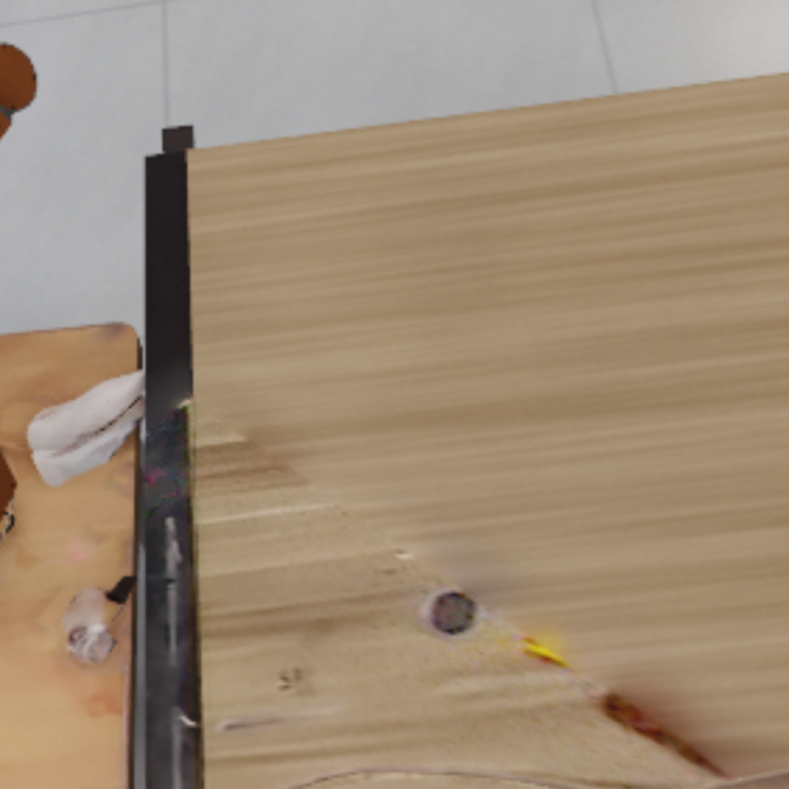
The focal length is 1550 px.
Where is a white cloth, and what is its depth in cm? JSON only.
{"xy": [82, 454], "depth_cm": 162.1}
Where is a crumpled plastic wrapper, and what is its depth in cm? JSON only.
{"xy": [99, 608], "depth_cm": 152.7}
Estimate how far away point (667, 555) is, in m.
1.45
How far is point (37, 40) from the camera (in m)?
3.08
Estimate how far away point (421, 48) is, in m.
2.91
